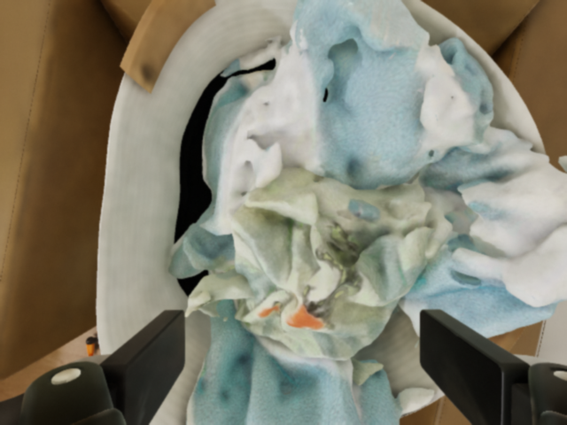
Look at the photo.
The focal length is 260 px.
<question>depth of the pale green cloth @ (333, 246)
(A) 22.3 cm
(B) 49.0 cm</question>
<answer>A</answer>
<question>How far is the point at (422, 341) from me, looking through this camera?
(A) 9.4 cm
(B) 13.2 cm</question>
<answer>A</answer>
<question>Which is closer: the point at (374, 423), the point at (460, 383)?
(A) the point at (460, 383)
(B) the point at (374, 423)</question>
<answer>A</answer>
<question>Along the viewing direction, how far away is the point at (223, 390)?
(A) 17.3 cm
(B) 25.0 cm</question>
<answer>B</answer>
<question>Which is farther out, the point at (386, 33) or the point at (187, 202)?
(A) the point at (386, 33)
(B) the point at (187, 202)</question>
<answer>B</answer>
